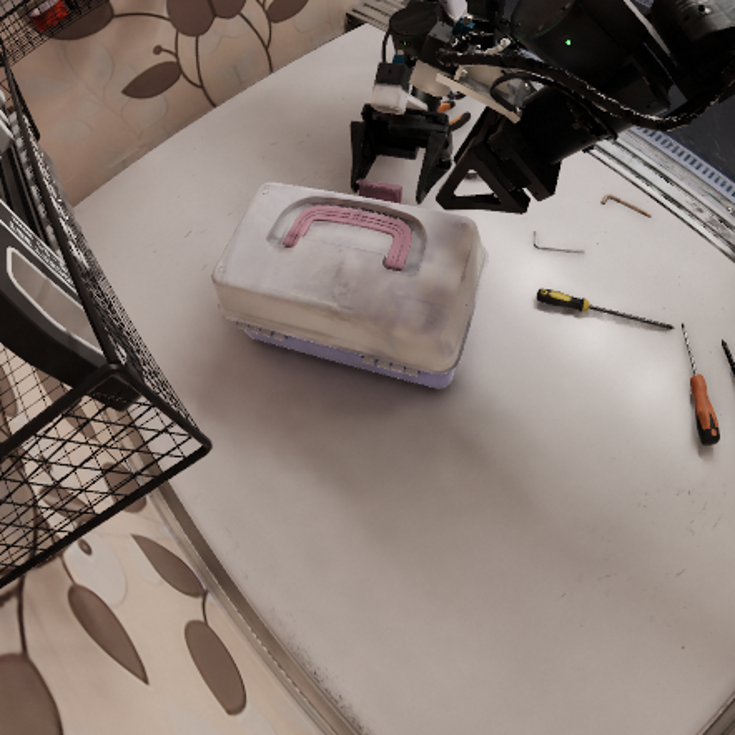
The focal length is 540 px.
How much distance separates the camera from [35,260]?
20.0 centimetres

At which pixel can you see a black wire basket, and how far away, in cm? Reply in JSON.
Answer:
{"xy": [83, 388], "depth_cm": 15.9}

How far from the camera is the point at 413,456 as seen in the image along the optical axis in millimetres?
553

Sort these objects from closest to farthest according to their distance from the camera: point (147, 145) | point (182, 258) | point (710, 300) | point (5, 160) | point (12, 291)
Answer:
point (12, 291) < point (5, 160) < point (710, 300) < point (182, 258) < point (147, 145)

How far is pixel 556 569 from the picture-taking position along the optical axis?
1.591 feet

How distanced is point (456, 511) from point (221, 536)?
0.24 meters

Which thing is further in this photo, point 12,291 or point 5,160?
point 5,160

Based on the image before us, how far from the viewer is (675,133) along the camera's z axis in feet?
2.19

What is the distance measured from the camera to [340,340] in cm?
52.1

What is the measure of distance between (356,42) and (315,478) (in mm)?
752

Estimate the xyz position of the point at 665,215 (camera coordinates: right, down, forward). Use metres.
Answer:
(0.395, -0.194, 0.619)

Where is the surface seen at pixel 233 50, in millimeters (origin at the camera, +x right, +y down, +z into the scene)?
(-248, -558, 830)

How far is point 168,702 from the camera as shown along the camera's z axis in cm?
31.6

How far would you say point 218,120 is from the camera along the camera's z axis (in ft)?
2.65

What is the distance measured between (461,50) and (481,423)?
36.4 centimetres

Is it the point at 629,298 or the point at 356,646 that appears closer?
the point at 356,646

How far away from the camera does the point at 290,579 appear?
51.9 centimetres

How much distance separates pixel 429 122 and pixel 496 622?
1.724 feet
